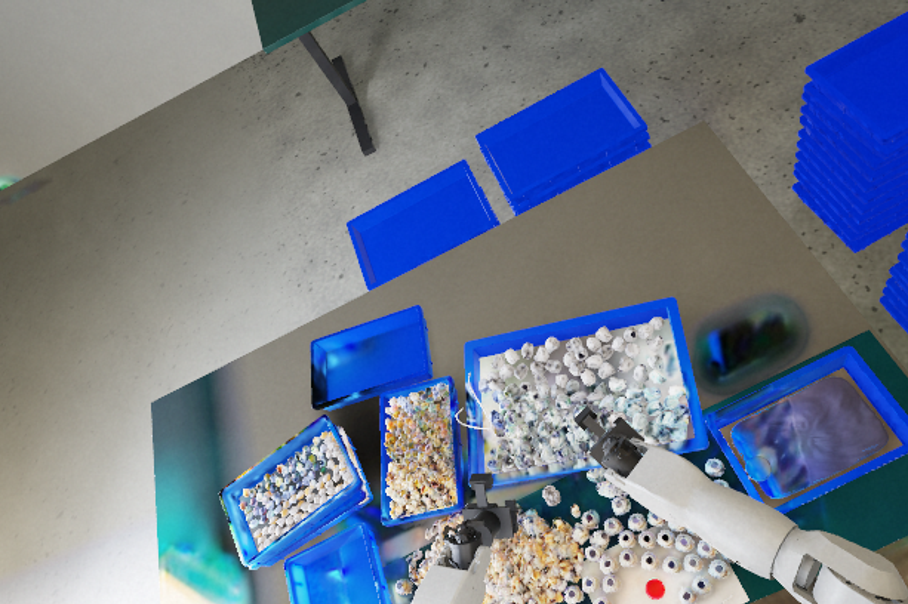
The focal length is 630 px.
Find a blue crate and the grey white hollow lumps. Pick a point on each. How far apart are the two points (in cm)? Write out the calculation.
Blue crate: pixel (268, 464), depth ≈ 166.6 cm
Grey white hollow lumps: pixel (615, 398), depth ≈ 153.0 cm
Difference in the image plane ≈ 91.6 cm
Depth difference = 166.6 - 153.0 = 13.6 cm
Straight-line distance = √(difference in the image plane² + depth difference²) = √(91.6² + 13.6²) = 92.6 cm
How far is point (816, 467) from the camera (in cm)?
137.2
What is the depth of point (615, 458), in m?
1.161
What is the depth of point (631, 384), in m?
1.535
